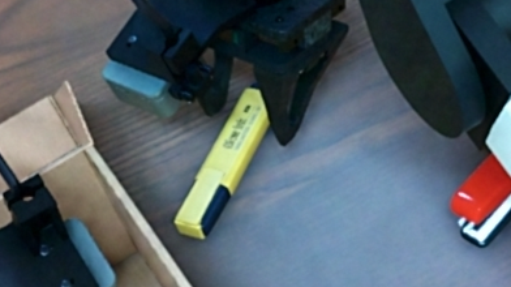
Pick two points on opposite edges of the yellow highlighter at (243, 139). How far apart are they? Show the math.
Actual span ≈ 2.3 cm
Endpoints: (223, 129), (256, 146)
Apparent span = √((256 − 223)² + (146 − 129)²) = 37 px
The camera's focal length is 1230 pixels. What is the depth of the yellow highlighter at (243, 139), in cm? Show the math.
Distance = focal length × actual span ÷ apparent span = 1230 × 2.3 ÷ 37 = 76.5 cm
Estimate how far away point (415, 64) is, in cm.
45.7
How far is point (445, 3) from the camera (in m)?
0.428
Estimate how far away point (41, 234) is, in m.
0.601
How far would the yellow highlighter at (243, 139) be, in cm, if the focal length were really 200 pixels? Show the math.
Distance = focal length × actual span ÷ apparent span = 200 × 2.3 ÷ 37 = 12.4 cm
